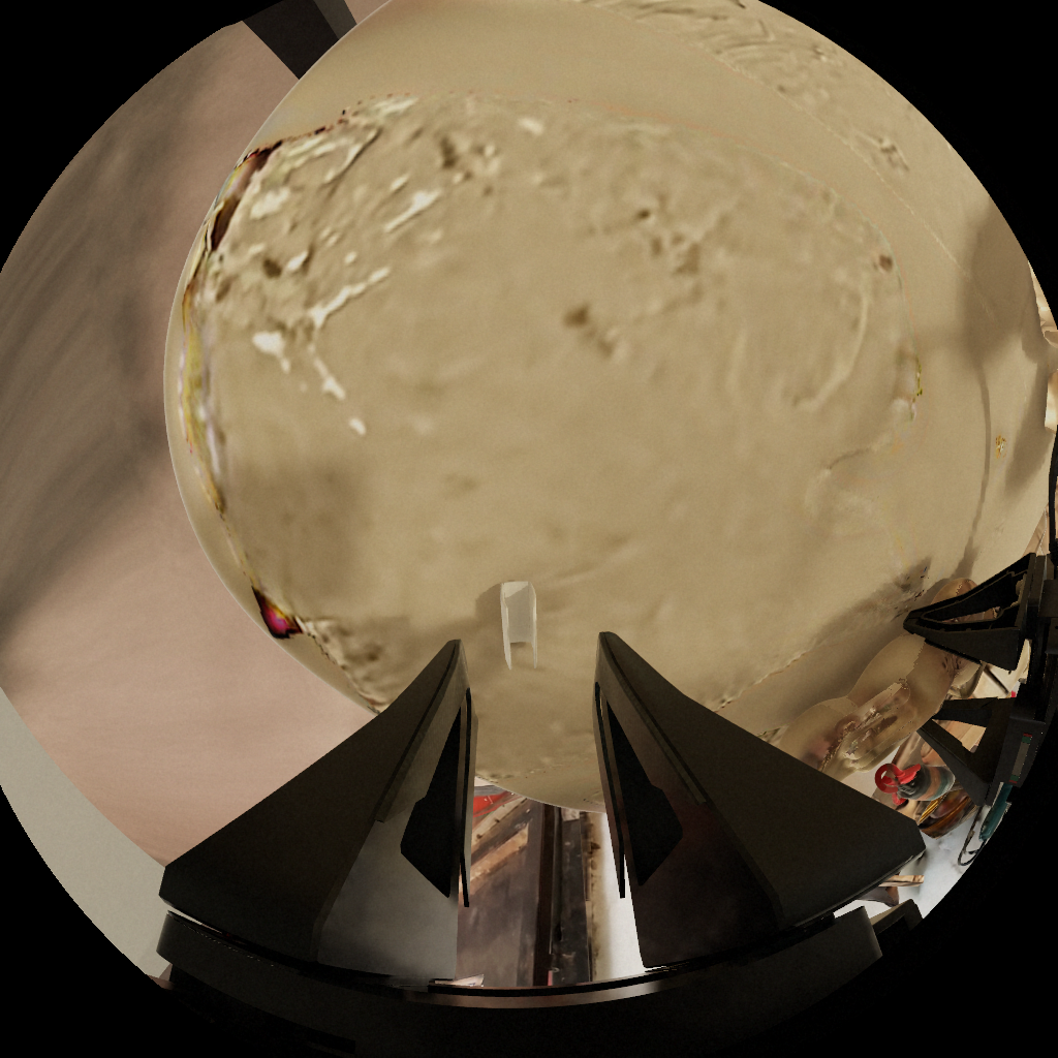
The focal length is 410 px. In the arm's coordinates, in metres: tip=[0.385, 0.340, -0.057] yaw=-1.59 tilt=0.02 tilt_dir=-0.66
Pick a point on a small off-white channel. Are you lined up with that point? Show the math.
Small off-white channel: at (515, 629)
Where the gripper would land: (523, 589)
Error right in the image ≈ -0.004 m
Error up in the image ≈ -0.016 m
Image right, in the arm's axes = (cos(yaw), sin(yaw)) = (cos(-1.59), sin(-1.59)) = (-0.019, -1.000)
Image up, in the arm's axes = (-sin(yaw), cos(yaw)) = (1.000, -0.019)
Move = error right × image right + error up × image up = -0.004 × (-0.019, -1.000) + (-0.016) × (1.000, -0.019) = (-0.016, 0.004) m
Target = tip + move = (0.385, 0.340) + (-0.016, 0.004) = (0.369, 0.344) m
Length of the move = √((-0.016)² + 0.004²) = 0.016 m
Lined up (within 0.02 m)? 0.016 < 0.02, so yes
